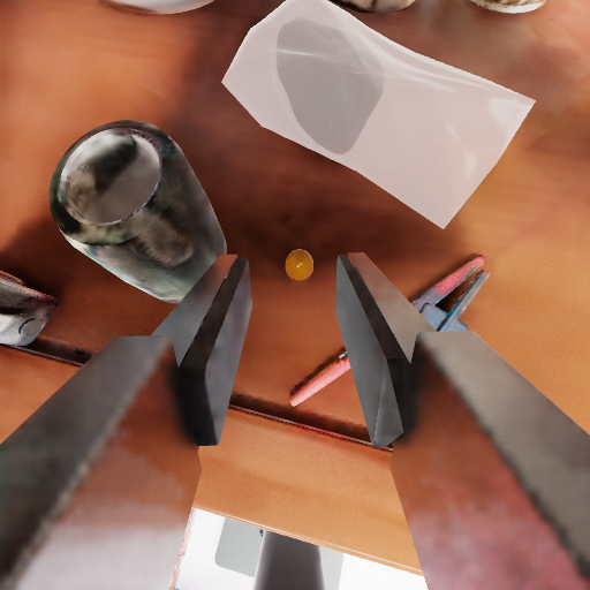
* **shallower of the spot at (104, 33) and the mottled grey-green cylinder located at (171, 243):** The mottled grey-green cylinder located at (171, 243)
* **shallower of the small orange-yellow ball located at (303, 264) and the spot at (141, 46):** The small orange-yellow ball located at (303, 264)
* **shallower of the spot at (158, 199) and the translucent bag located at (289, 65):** The spot at (158, 199)
